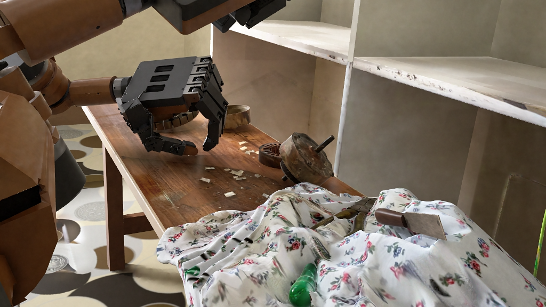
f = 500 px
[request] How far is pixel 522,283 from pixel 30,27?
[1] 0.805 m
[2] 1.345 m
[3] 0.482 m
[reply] [3]
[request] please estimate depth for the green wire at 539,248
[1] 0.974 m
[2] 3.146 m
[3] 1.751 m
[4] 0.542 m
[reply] [4]
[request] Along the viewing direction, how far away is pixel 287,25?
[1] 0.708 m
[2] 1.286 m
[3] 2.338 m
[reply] [2]
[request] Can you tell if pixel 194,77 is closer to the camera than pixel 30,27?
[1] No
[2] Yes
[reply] [1]
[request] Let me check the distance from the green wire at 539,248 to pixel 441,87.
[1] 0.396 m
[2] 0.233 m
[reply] [2]
